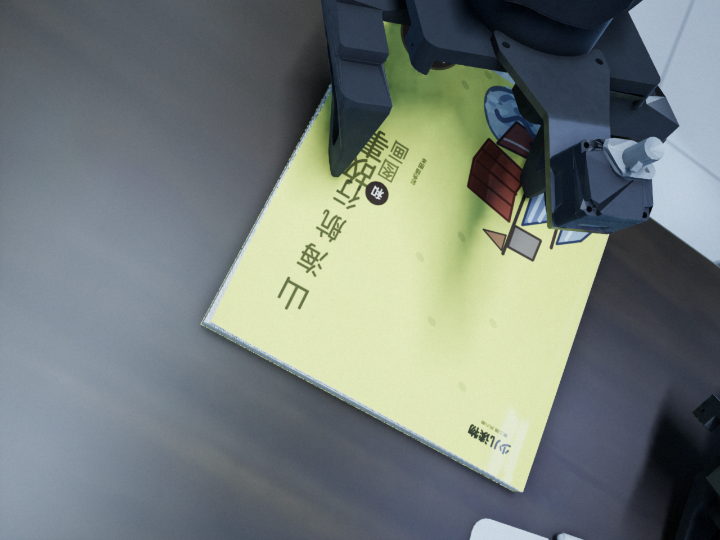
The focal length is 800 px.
Give the range difference of the point at (710, 65) relative to the point at (604, 497).
A. 46.3 inches B. 22.1 inches
A
Let me know the depth of the point at (85, 429).
A. 12.7 inches B. 35.3 inches C. 59.0 inches D. 21.1 inches
A
How far would I have to move to get from the point at (604, 497) to the point at (189, 234) in a straight line?
A. 6.1 inches B. 9.5 inches
B
Give me the depth of the point at (563, 503).
A. 3.4 inches B. 7.3 inches C. 15.5 inches
C
How far does the camera sit from the point at (379, 102)?
A. 16.8 inches B. 11.9 inches
B
Let me know the depth of the point at (189, 234).
A. 14.0 inches B. 1.4 inches C. 3.0 inches D. 6.5 inches
A
Camera distance of the point at (165, 464)?
A. 13.0 inches B. 8.7 inches
A
